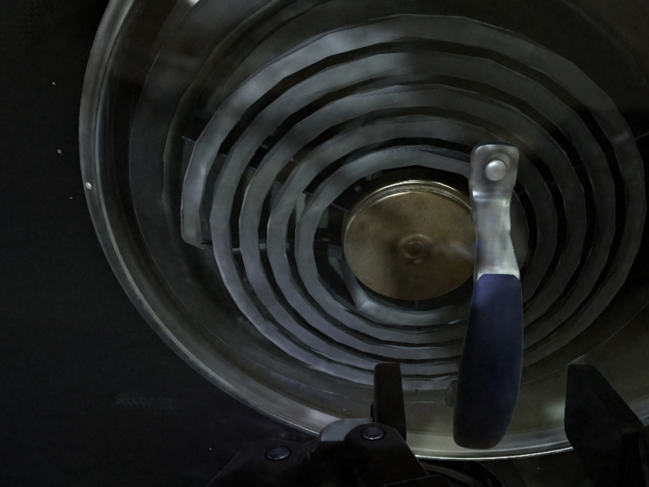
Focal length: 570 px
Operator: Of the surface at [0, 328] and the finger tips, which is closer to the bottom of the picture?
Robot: the finger tips
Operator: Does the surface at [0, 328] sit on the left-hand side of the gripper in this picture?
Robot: yes
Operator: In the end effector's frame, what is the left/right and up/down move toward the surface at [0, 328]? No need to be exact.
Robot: 23cm left; 3cm down
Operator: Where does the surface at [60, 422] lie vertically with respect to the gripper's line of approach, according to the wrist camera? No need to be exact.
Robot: 10cm down
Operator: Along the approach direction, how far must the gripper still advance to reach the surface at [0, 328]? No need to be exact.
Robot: 13cm
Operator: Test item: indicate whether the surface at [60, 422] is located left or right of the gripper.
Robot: left
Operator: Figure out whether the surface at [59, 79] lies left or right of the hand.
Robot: left
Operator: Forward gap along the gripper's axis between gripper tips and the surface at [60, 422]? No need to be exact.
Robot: 16cm
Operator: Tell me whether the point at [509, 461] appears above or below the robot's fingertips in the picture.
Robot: below
